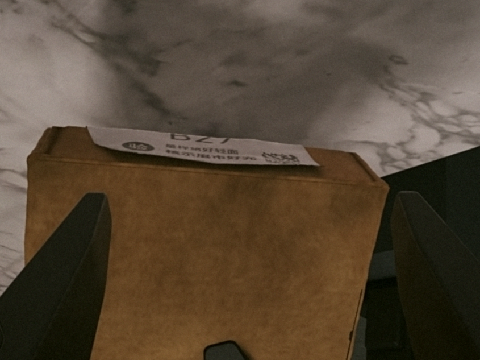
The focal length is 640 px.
**Question:** Hey, is the spot at (62, 111) within 50 cm of your fingertips right now? Reply YES or NO.
**Answer:** YES.

**Question:** Find: distance between gripper tips and the spot at (257, 320). Report lengths in centimeters. No need to be exact.
**Answer:** 9 cm.

